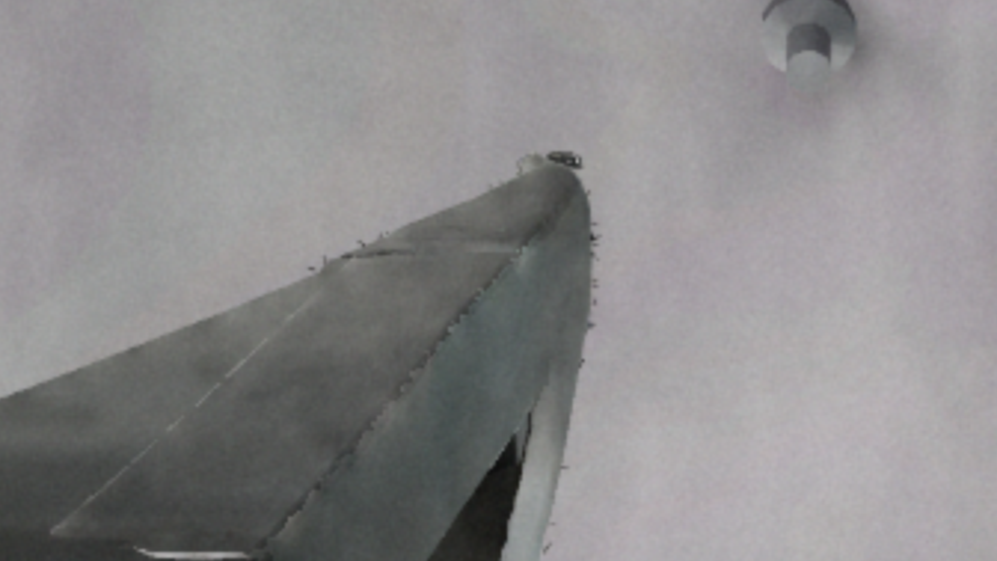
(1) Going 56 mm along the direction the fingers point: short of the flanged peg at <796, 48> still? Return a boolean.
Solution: false
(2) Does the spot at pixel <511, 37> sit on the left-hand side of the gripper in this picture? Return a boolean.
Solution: true
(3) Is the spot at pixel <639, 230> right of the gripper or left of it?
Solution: left
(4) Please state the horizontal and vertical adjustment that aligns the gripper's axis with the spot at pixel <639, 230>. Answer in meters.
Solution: 0.016 m left; 0.022 m down
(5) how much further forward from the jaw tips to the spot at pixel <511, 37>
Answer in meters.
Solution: about 0.034 m
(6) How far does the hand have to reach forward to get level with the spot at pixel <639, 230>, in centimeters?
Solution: about 3.4 cm
